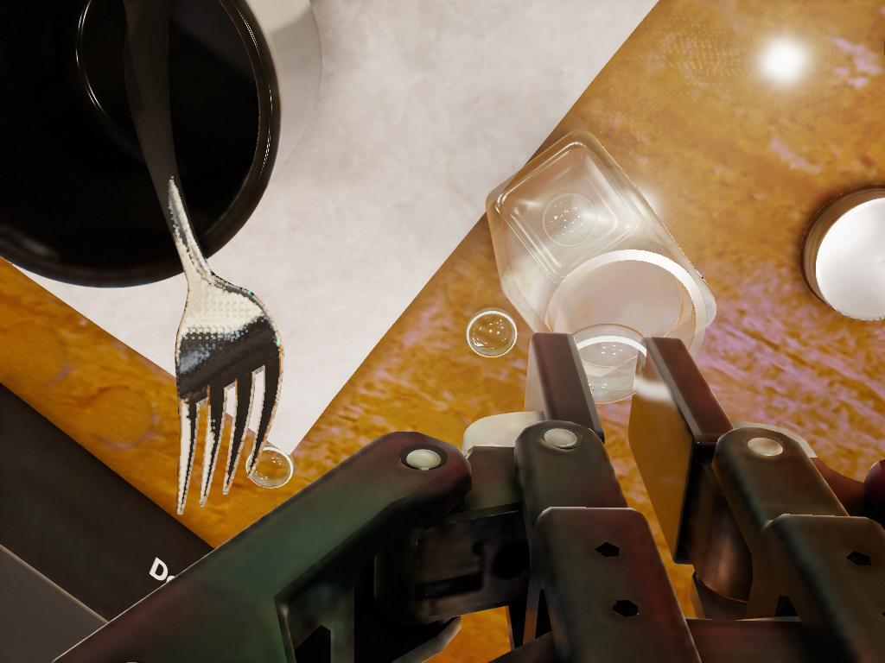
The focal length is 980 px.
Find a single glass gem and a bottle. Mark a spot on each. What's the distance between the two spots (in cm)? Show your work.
Single glass gem: pixel (488, 325), depth ~ 32.6 cm
Bottle: pixel (595, 272), depth ~ 31.3 cm
Difference in the image plane ~ 3.8 cm
Depth difference = 32.6 - 31.3 = 1.3 cm
Straight-line distance = sqrt(difference in the image plane**2 + depth difference**2) = sqrt(3.8**2 + 1.3**2) = 4.0 cm
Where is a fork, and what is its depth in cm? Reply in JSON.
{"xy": [207, 352], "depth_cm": 21.0}
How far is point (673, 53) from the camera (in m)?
0.30
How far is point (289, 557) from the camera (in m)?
0.10
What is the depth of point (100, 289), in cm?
32.1
